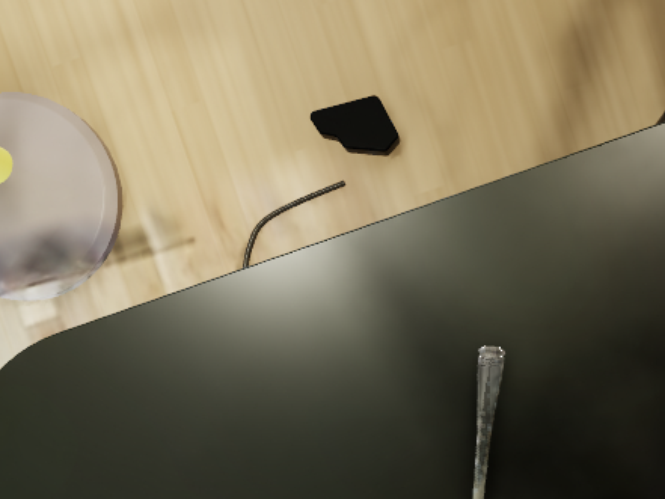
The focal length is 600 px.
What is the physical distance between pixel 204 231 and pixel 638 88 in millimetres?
770

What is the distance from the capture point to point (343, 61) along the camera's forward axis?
1.12 m

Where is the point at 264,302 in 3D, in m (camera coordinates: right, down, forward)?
(-0.031, 0.028, 0.319)

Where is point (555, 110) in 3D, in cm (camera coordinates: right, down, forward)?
(37.7, -23.2, 101.9)

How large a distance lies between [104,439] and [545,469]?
0.22 metres

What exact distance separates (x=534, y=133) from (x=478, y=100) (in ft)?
0.36

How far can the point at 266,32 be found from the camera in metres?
1.16

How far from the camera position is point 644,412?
0.857 feet

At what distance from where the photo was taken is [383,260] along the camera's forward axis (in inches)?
12.08

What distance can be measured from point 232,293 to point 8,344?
3.321ft

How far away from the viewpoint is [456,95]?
1066mm

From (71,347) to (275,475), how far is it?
120 millimetres

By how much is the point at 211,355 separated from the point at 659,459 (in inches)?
9.05

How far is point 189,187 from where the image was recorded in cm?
115.7

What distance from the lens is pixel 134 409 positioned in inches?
12.88

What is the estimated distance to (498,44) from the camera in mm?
1061

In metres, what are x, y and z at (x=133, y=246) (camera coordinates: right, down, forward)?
(-0.319, 0.009, 1.166)

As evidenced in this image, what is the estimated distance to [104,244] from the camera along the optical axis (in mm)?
1158
